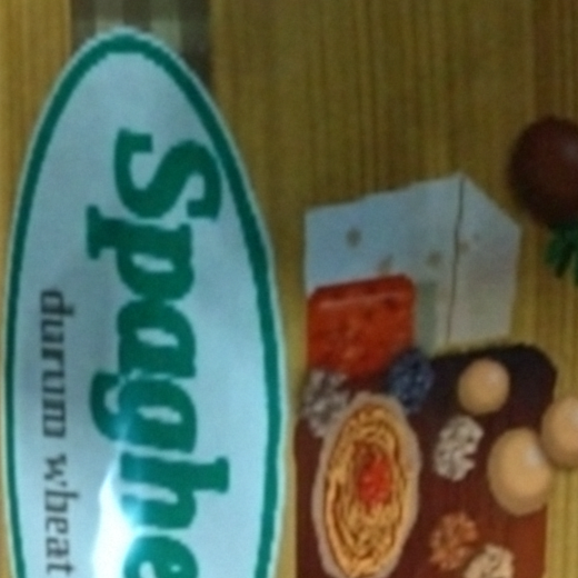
The photo places the spot at (91,21) at a depth of 10.1 cm.
distance from the spot at (430,527) to the spot at (327,167) is roughly 4.1 cm
The spot at (449,554) sits 10.4 cm from the camera.
